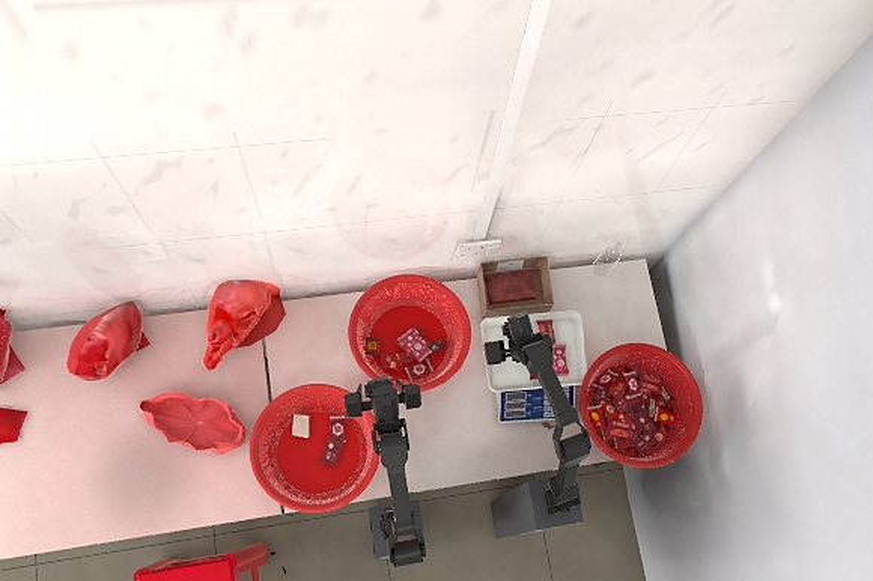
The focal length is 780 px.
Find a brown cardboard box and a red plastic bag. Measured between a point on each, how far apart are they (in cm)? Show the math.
Brown cardboard box: pixel (542, 285), depth ~ 241.0 cm
Red plastic bag: pixel (118, 321), depth ~ 206.7 cm
Offset in the image plane ~ 116.0 cm
Depth offset = 241.0 - 206.7 = 34.3 cm
Total distance = sqrt(offset in the image plane**2 + depth offset**2) = sqrt(116.0**2 + 34.3**2) = 121.0 cm
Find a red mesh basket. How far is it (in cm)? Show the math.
Pixel: (291, 471)
Edges: (315, 384), (315, 513)
Span in the image = 513 - 384 = 129 px
True span ~ 34.6 cm
Distance from the camera = focal length * true span / span in the image = 780 * 34.6 / 129 = 209.2 cm
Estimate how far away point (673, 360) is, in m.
2.291
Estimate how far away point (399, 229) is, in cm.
199.3
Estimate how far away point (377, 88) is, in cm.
138.4
